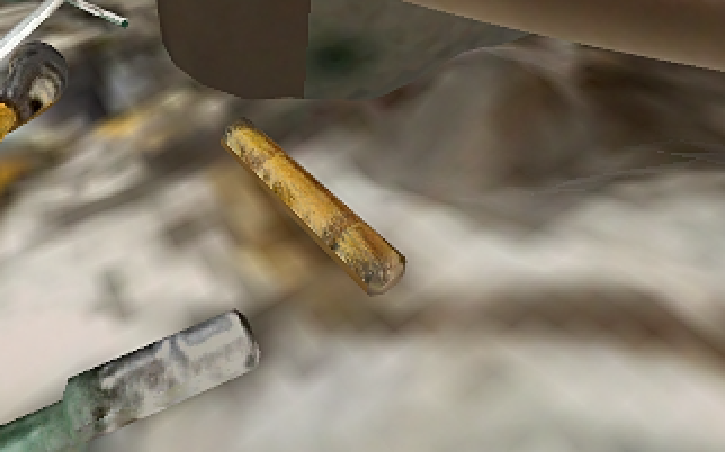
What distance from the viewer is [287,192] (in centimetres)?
16.2

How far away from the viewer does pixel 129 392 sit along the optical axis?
12.0 centimetres

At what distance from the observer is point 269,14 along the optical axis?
17.3cm

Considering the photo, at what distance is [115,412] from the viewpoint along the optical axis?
0.119 m

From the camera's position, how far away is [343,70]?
0.190m

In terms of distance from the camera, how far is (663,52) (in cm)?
10.4

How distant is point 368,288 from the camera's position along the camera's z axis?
0.483 feet
